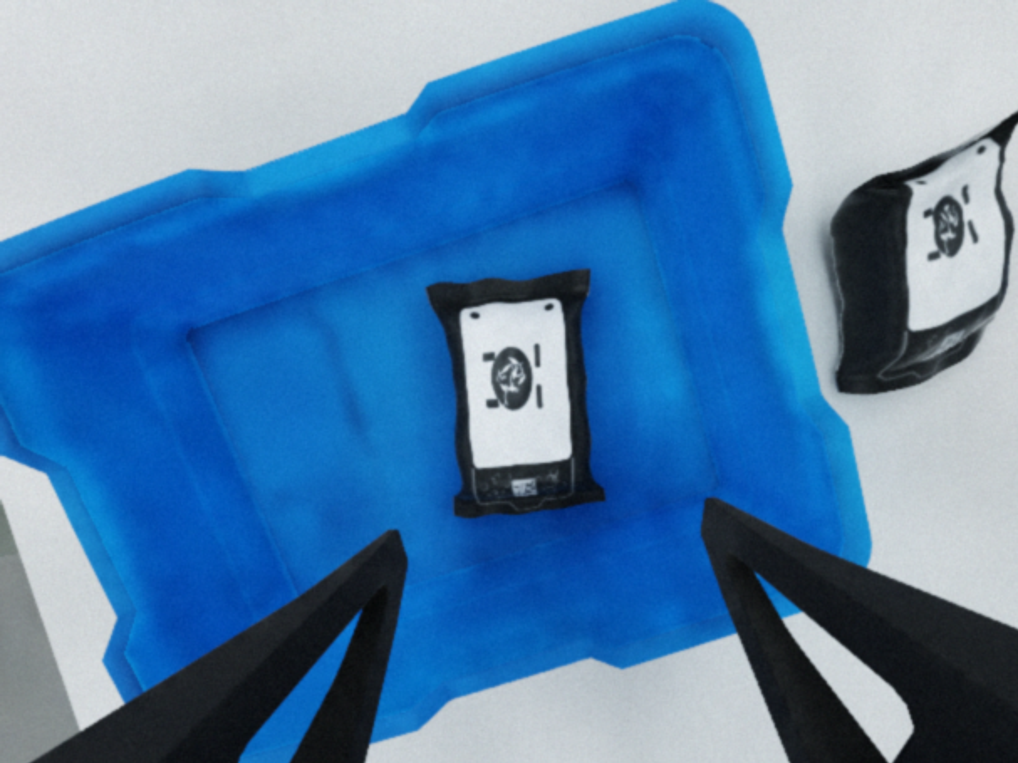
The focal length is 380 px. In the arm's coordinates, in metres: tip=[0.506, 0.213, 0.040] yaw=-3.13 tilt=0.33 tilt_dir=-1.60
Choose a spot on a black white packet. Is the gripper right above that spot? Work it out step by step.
Black white packet: pixel (931, 309)
Where the gripper would land: (544, 456)
Error right in the image ~ 0.195 m
Error up in the image ~ 0.058 m
Image right, in the arm's axes = (cos(yaw), sin(yaw)) = (cos(-3.13), sin(-3.13)) = (-1.000, -0.012)
Image up, in the arm's axes = (-sin(yaw), cos(yaw)) = (0.012, -1.000)
Move = error right * image right + error up * image up = 0.195 * (-1.000, -0.012) + 0.058 * (0.012, -1.000) = (-0.194, -0.060) m
New position = tip + move = (0.506, 0.213) + (-0.194, -0.060) = (0.312, 0.153) m
Distance to move = sqrt((-0.194)**2 + (-0.060)**2) = 0.203 m
Lined up (within 0.02 m)? 0.203 >= 0.02, so no
